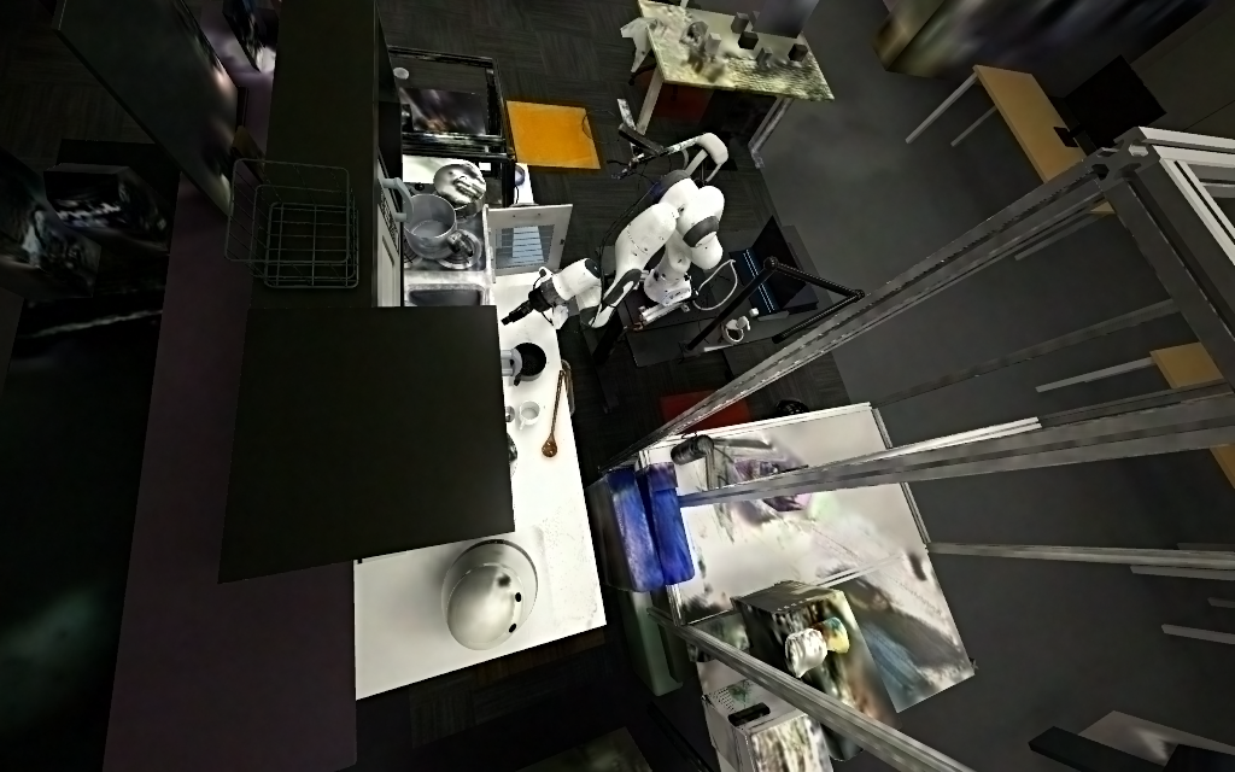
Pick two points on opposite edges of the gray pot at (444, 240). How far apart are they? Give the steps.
Actual size ≈ 12.4 cm
Opposite edges: (407, 241), (455, 219)
Size in the image = √((455 - 407)² + (241 - 219)²) = 53 px
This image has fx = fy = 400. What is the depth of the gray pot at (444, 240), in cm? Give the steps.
Depth = focal length × actual size / size in the image = 400 × 12.4 / 53 = 93.6 cm
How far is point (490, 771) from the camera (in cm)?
176.9
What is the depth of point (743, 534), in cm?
162.5
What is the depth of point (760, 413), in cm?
271.8
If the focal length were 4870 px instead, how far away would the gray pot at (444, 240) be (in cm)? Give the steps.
Depth = focal length × actual size / size in the image = 4870 × 12.4 / 53 = 1139.4 cm
